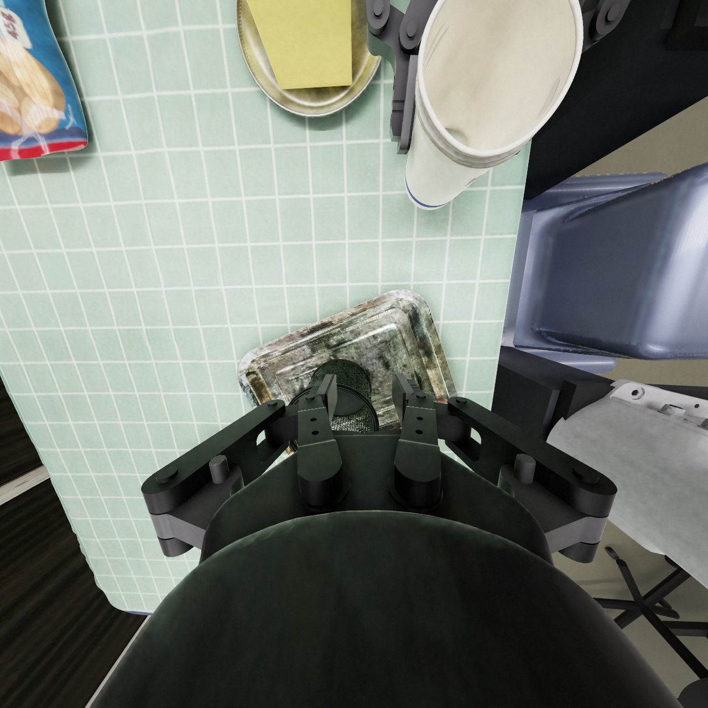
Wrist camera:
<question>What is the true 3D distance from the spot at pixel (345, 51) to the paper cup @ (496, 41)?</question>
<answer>Roughly 13.7 cm.</answer>
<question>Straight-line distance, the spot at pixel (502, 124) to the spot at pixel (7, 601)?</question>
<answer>Roughly 117.2 cm.</answer>
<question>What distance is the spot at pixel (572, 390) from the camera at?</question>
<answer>Roughly 26.9 cm.</answer>
